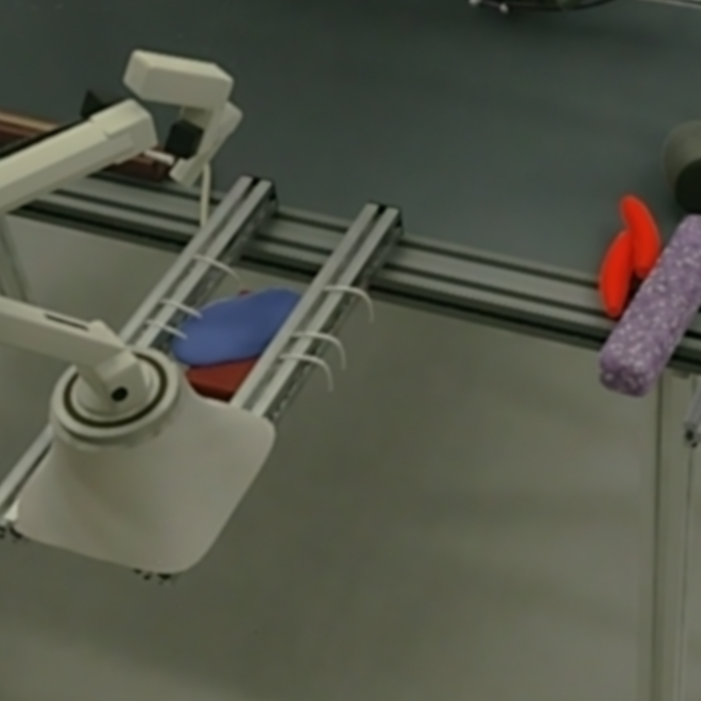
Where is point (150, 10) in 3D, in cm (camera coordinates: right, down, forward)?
(-20.1, -34.4, 167.9)

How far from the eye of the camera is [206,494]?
1.142 m

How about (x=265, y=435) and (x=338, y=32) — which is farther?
(x=338, y=32)

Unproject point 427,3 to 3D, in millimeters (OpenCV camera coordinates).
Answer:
(78, -348, 1630)

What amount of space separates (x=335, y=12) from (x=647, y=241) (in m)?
0.502

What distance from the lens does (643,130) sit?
1447mm

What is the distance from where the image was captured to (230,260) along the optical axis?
54.05 inches

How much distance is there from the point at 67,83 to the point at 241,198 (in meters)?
0.294

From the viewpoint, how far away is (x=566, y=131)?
1459 millimetres

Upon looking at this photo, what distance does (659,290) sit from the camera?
1240 mm

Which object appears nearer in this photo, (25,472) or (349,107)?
(25,472)

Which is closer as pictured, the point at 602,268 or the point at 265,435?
the point at 265,435

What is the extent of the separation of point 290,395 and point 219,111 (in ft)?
0.933

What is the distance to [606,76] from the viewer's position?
1.510m

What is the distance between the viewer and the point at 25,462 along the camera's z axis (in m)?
1.206

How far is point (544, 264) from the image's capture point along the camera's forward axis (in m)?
1.337

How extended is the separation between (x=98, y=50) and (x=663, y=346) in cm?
71.1

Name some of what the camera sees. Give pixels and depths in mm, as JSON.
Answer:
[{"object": "grey cylinder", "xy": [698, 181], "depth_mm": 1320}, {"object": "speckled purple block", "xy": [647, 333], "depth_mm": 1209}, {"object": "curved red rods", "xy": [623, 255], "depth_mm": 1296}]
